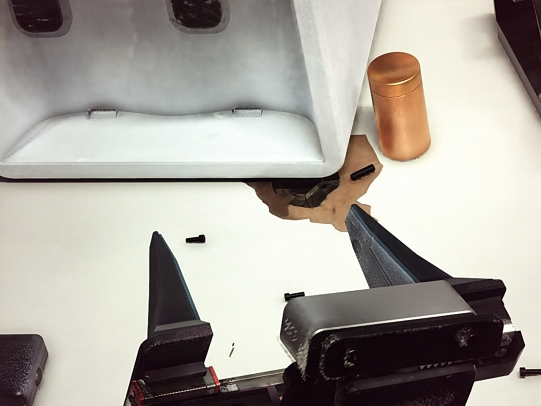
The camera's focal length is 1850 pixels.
> farther from camera: the point at (96,183) or the point at (427,308)? Format: JSON
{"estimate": "point at (96,183)"}
> Tell me the distance between the point at (172,113) and the copper coloured cylinder near (400,135). Use centimetres. No need to be exact. Format: JSON
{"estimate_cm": 16}
> Assess if the point at (99,231) is at a larger distance from the camera than the point at (160,399). Format: JSON
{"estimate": true}
> Could you tell me how far apart the point at (7,305) and the point at (96,183) really are, in centimetres? No need to be exact. Format: JSON
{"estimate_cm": 12}
> Find the depth of the copper coloured cylinder near (400,135). Use centimetres. No need to be exact. Format: JSON
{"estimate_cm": 117}
> Straight-line distance, the point at (427,308) to the point at (99,231), in centimetres? No need to be exact. Format: JSON
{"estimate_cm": 55}
